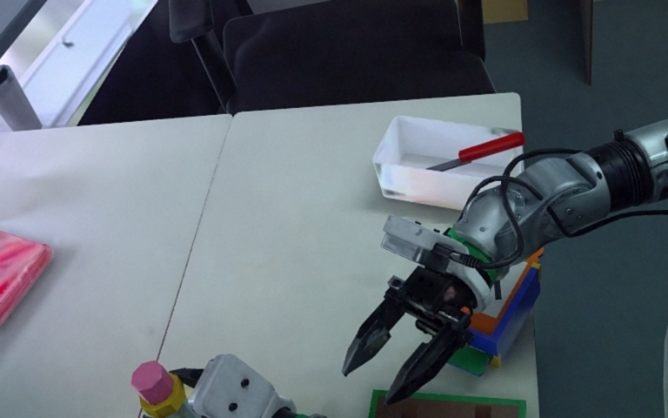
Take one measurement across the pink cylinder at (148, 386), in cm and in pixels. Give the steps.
True size ≈ 2.8 cm
Endpoints: (140, 395), (165, 370)
Size in the image = √((165 − 140)² + (395 − 370)²) = 35 px
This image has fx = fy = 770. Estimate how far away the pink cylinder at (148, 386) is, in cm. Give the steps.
Depth = focal length × true size ÷ size in the image = 770 × 2.8 ÷ 35 = 61.6 cm
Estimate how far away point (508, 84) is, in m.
2.253
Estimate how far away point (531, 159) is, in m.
2.030
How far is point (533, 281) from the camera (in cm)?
74.6
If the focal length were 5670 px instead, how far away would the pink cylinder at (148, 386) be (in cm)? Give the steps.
Depth = focal length × true size ÷ size in the image = 5670 × 2.8 ÷ 35 = 453.6 cm
